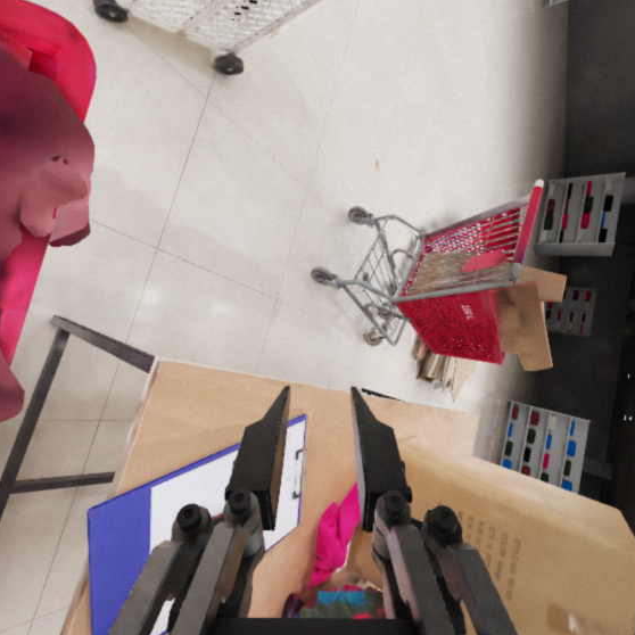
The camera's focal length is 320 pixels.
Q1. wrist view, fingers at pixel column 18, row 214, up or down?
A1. Up.

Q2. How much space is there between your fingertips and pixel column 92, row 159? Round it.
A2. 27cm.

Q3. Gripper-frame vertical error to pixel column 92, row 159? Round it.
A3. Up by 10cm.

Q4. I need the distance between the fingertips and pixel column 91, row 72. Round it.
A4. 31cm.

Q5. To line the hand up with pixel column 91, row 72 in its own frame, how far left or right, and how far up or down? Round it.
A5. Left by 18cm and up by 16cm.

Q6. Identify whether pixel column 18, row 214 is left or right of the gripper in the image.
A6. Left.

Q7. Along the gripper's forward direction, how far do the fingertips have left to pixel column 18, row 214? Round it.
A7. 12cm.

